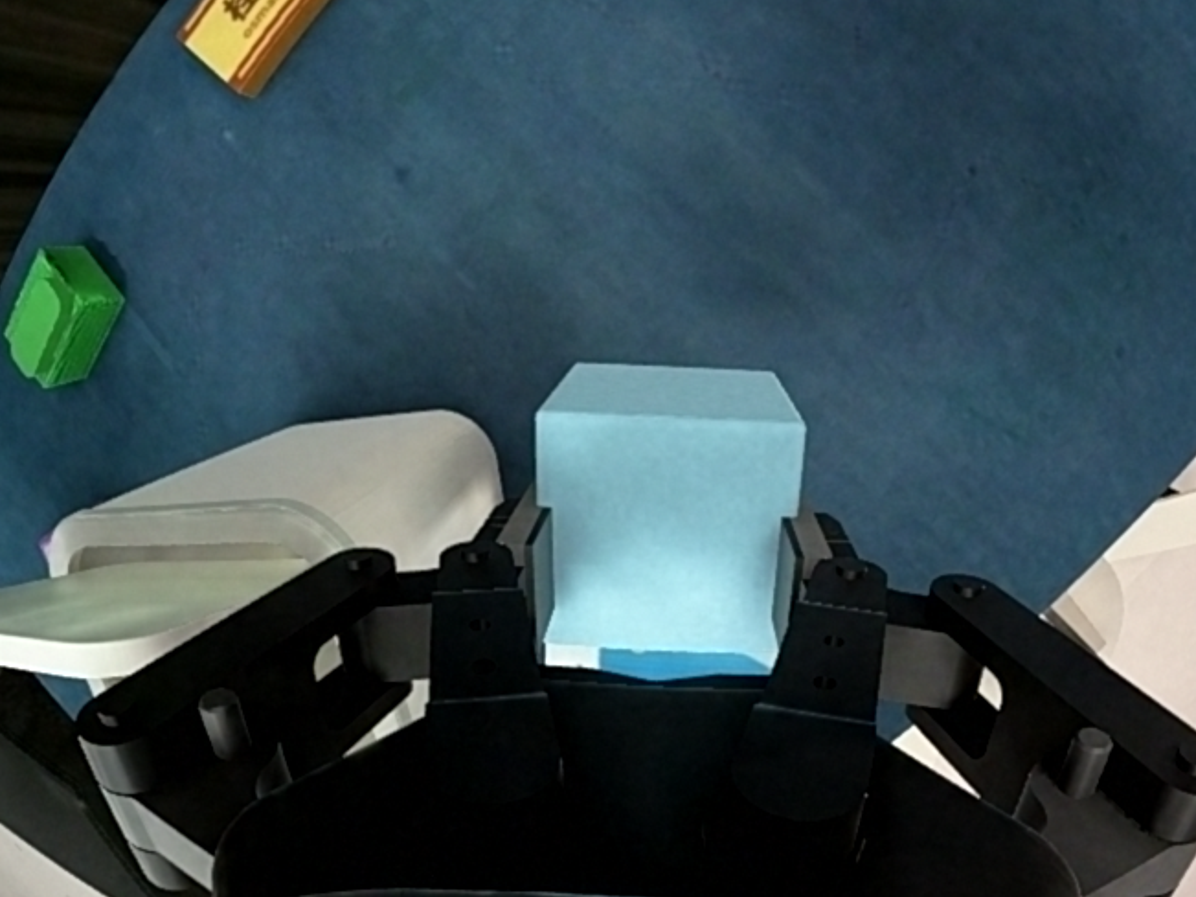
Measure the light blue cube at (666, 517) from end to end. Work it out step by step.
Physical size ≈ 6.4 cm
Endpoints: (661, 650), (673, 368)
Apparent size = √((673 − 661)² + (650 − 368)²) = 282 px
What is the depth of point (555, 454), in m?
0.132
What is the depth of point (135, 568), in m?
0.193
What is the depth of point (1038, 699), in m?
0.082
